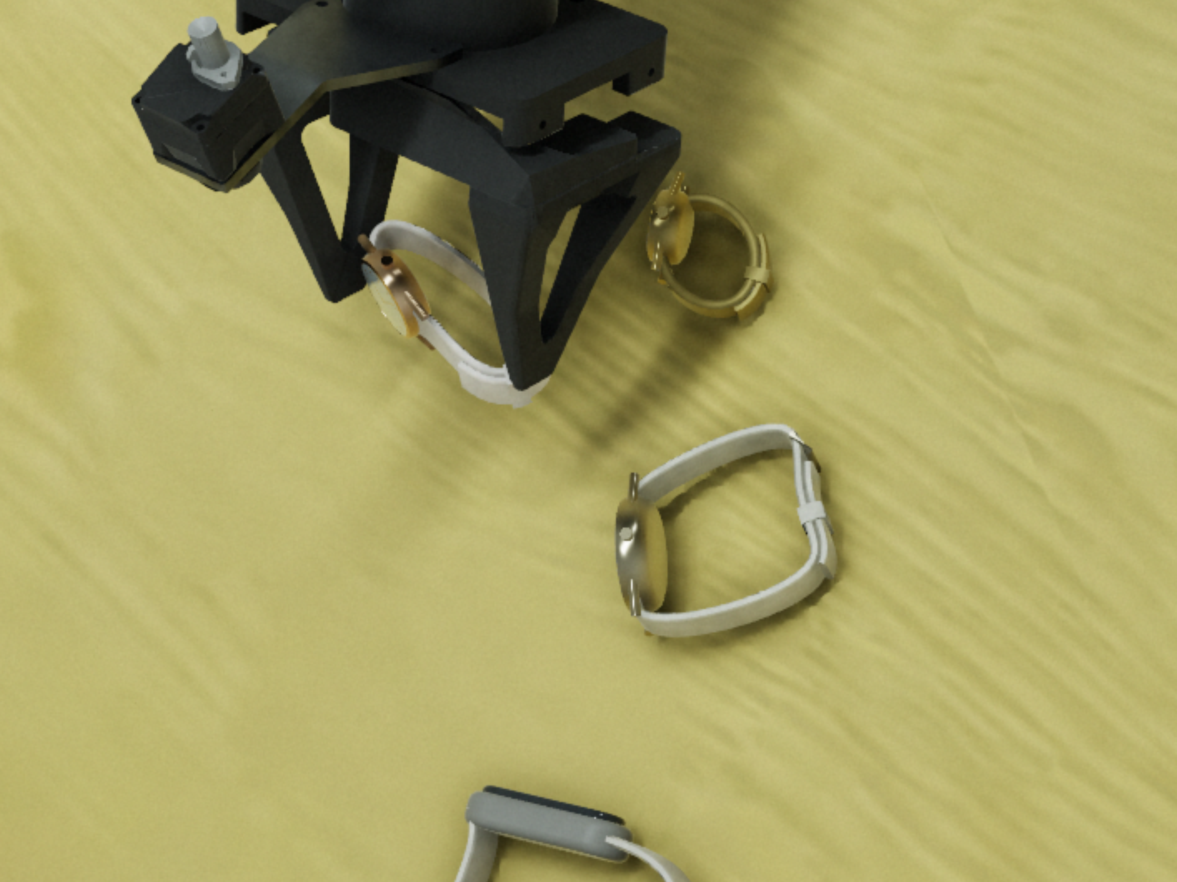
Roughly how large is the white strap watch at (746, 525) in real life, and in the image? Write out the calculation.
Actual span ≈ 5.9 cm
Edges: (618, 568), (822, 500)
Apparent span = √((822 − 618)² + (568 − 500)²) = 215 px
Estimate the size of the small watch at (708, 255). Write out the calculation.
Actual span ≈ 4.1 cm
Edges: (652, 211), (764, 298)
Apparent span = √((764 − 652)² + (298 − 211)²) = 142 px
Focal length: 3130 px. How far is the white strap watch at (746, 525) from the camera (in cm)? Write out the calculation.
Distance from the camera = focal length × actual span / apparent span = 3130 × 5.9 / 215 = 85.9 cm
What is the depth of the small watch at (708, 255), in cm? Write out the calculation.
Distance from the camera = focal length × actual span / apparent span = 3130 × 4.1 / 142 = 90.4 cm
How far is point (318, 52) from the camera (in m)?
0.795
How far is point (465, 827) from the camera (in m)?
0.885
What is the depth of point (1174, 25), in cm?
88.1
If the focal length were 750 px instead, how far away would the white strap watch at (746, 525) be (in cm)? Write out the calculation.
Distance from the camera = focal length × actual span / apparent span = 750 × 5.9 / 215 = 20.6 cm
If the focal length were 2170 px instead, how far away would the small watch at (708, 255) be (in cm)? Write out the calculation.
Distance from the camera = focal length × actual span / apparent span = 2170 × 4.1 / 142 = 62.7 cm
